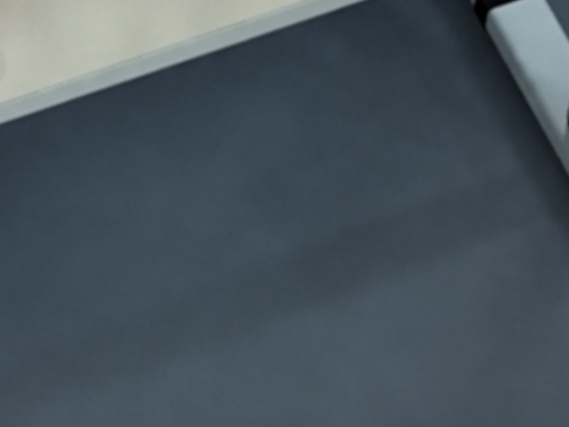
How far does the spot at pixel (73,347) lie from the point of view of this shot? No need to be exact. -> 16 ft
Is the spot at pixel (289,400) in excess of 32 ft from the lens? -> No
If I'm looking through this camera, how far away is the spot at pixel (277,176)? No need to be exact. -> 17 ft
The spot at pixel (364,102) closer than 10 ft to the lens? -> No
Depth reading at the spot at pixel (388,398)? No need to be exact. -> 16 ft
